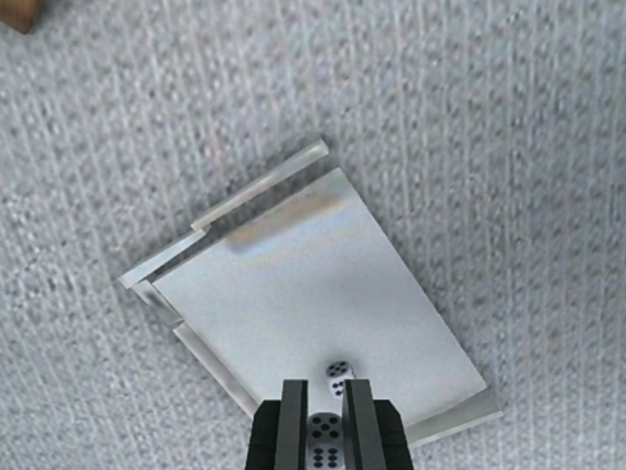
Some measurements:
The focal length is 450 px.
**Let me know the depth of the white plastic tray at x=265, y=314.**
19.2 centimeters.

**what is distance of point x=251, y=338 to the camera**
19.6 centimeters.

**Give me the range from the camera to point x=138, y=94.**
16.8 centimeters.

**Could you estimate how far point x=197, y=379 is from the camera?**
21.1 centimeters.

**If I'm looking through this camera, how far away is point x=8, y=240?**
18.8 centimeters.

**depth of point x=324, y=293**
19.0 centimeters.

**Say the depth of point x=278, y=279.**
18.7 centimeters.

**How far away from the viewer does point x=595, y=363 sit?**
20.6 centimeters.

